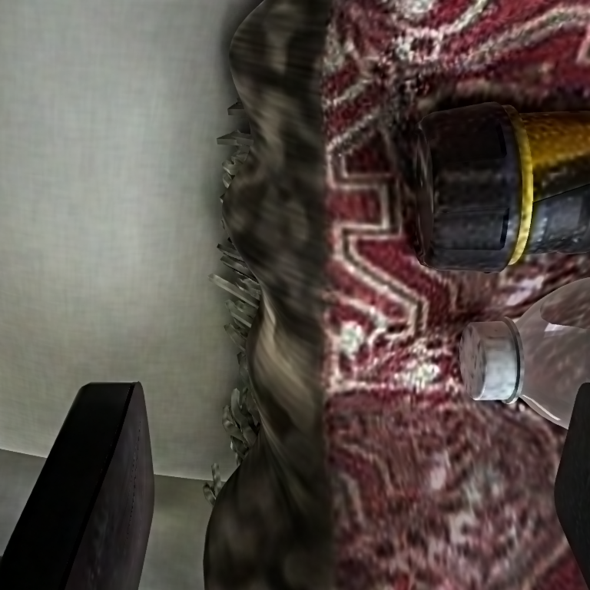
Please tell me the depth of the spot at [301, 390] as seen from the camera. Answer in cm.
Approx. 29.7 cm
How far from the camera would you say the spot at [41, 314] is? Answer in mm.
Approx. 331 mm
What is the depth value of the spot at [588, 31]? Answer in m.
Approx. 0.216 m
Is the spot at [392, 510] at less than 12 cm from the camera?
No
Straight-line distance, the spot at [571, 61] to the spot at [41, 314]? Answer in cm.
Approx. 25.2 cm
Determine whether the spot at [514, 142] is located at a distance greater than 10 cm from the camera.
Yes
